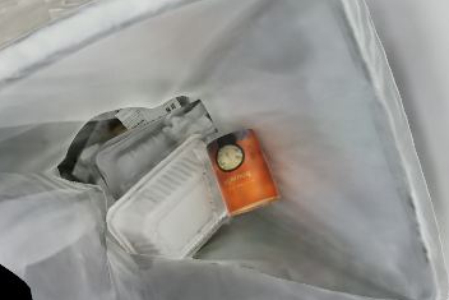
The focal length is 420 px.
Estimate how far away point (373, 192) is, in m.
0.385
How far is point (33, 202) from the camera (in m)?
0.381
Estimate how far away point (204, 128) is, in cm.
73.0
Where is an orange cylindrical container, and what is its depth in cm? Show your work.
Pixel: (235, 167)
Edge pixels: (217, 180), (267, 162)
Span in pixels = sqrt((267 - 217)^2 + (180 - 162)^2) = 53 px
Real span: about 7.4 cm
Depth = focal length * real span / span in pixels = 420 * 7.4 / 53 = 58.6 cm
